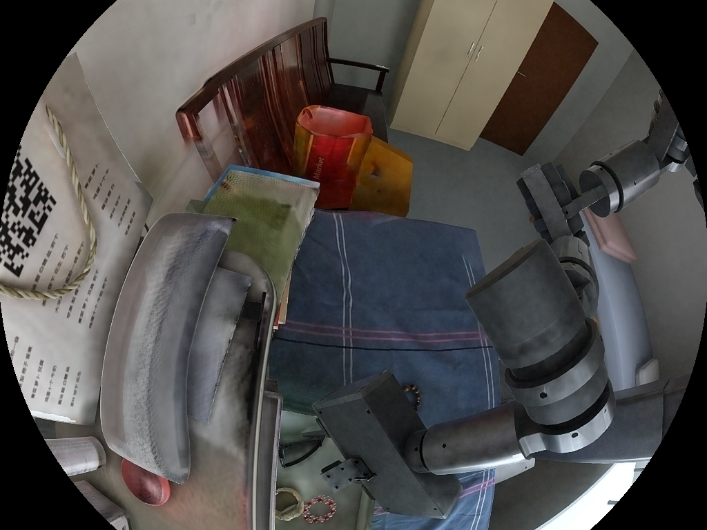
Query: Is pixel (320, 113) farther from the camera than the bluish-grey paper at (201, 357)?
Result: yep
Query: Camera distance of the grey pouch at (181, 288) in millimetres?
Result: about 161 millimetres
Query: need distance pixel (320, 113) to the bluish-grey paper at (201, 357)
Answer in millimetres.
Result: about 879 millimetres
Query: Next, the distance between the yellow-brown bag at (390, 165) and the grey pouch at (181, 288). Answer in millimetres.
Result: about 673 millimetres
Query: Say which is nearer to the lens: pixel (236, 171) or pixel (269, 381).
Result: pixel (269, 381)
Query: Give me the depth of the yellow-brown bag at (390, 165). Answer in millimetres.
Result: about 697 millimetres
